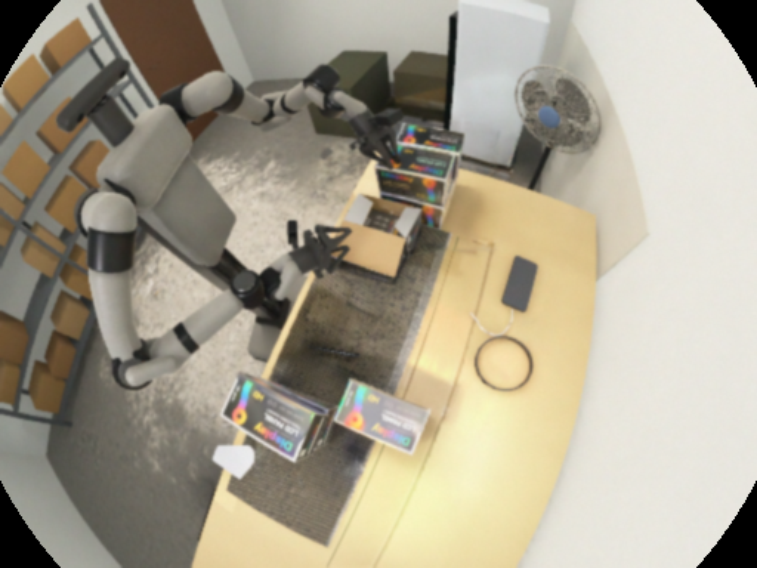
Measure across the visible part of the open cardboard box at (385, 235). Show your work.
Physical size ≈ 18.5 cm
Edges: (343, 221), (410, 244)
Apparent size = √((410 - 343)² + (244 - 221)²) = 71 px
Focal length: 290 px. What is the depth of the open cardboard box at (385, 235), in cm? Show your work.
Depth = focal length × physical size / apparent size = 290 × 18.5 / 71 = 75.6 cm
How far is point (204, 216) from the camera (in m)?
0.615
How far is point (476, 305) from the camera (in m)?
0.747
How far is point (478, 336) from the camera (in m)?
0.703
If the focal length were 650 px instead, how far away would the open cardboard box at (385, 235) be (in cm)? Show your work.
Depth = focal length × physical size / apparent size = 650 × 18.5 / 71 = 169.4 cm
